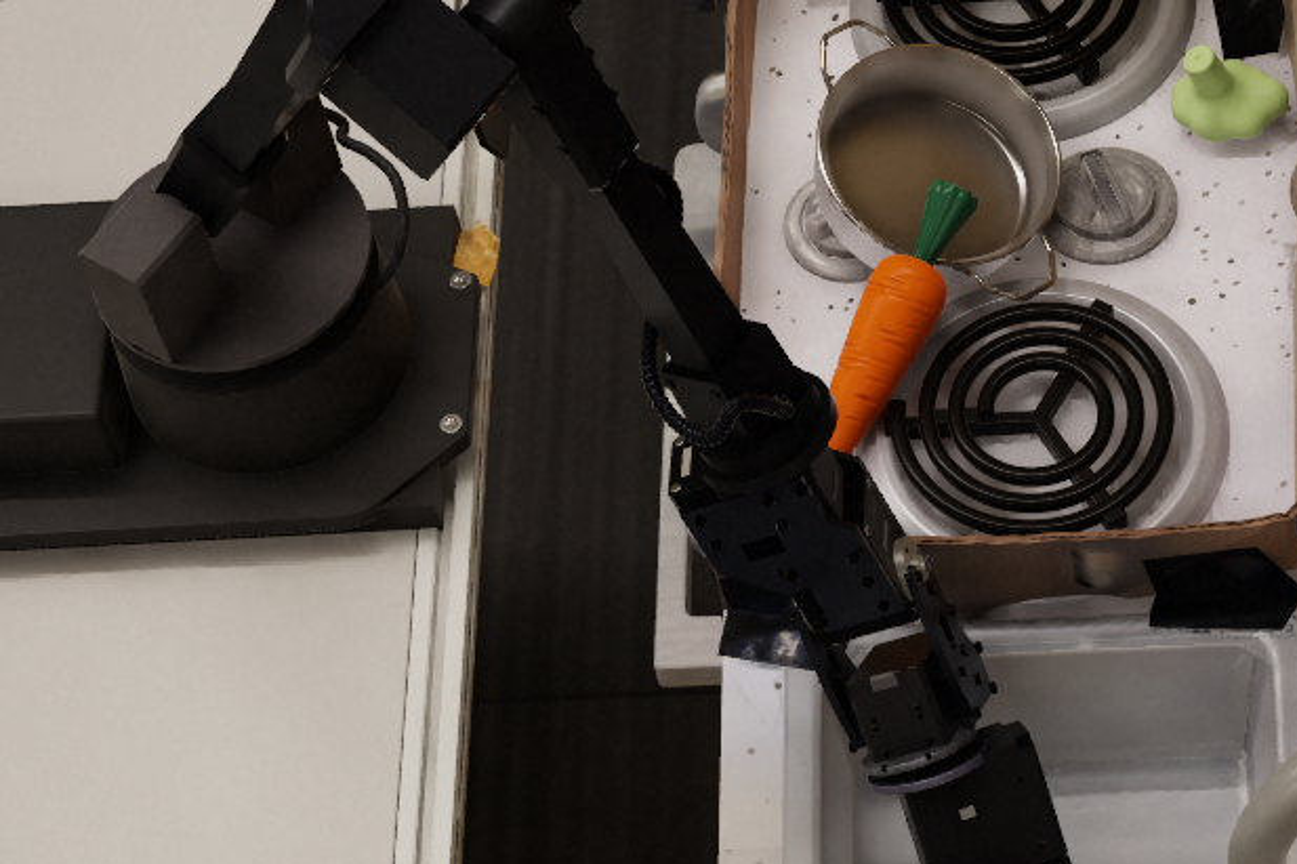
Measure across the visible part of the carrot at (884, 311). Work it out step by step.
Real size ≈ 2.8 cm
Opposite edges: (859, 299), (928, 334)
Size in the image = √((928 − 859)² + (334 − 299)²) = 77 px
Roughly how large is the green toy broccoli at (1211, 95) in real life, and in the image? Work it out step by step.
Real size ≈ 3.8 cm
Opposite edges: (1179, 82), (1271, 121)
Size in the image = √((1271 − 1179)² + (121 − 82)²) = 100 px
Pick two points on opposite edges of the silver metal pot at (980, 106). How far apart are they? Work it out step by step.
Real size ≈ 9.5 cm
Opposite edges: (816, 153), (1061, 166)
Size in the image = √((1061 − 816)² + (166 − 153)²) = 245 px
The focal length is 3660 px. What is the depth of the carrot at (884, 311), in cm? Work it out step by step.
Depth = focal length × real size / size in the image = 3660 × 2.8 / 77 = 133.1 cm
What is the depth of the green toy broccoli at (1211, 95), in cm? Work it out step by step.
Depth = focal length × real size / size in the image = 3660 × 3.8 / 100 = 139.1 cm
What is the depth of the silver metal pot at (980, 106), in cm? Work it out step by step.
Depth = focal length × real size / size in the image = 3660 × 9.5 / 245 = 141.9 cm
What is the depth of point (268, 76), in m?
1.16
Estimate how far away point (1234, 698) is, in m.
1.31
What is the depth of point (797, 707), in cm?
128.8
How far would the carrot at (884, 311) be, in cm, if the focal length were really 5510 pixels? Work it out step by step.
Depth = focal length × real size / size in the image = 5510 × 2.8 / 77 = 200.4 cm
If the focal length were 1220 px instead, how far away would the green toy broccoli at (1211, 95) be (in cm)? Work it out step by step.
Depth = focal length × real size / size in the image = 1220 × 3.8 / 100 = 46.4 cm
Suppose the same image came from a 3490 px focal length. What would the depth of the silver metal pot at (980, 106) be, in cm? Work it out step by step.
Depth = focal length × real size / size in the image = 3490 × 9.5 / 245 = 135.3 cm
